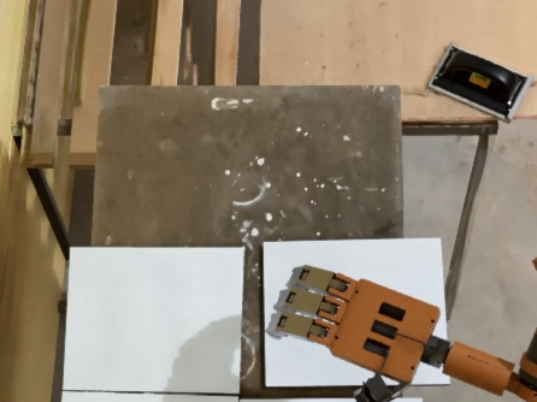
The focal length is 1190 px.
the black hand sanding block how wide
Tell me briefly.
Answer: About 0.10 m.
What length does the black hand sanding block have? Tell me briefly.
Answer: Approximately 0.18 m.
